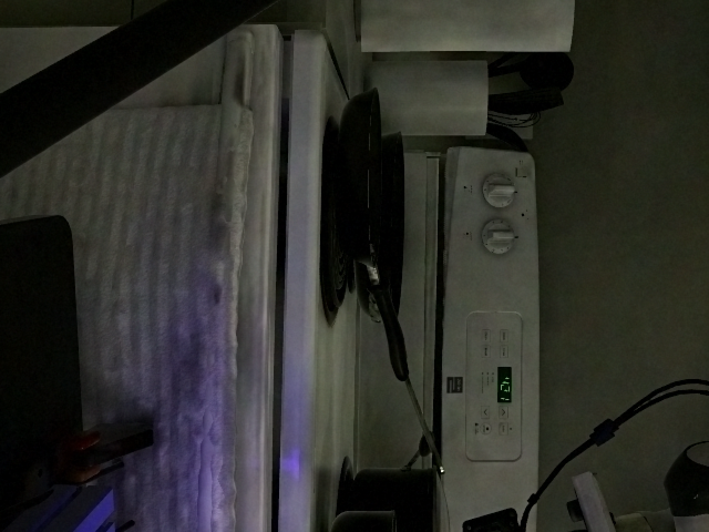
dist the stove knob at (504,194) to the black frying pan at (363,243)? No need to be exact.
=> 19 inches.
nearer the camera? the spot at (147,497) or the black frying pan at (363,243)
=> The spot at (147,497).
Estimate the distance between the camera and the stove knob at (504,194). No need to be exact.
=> 51 inches.
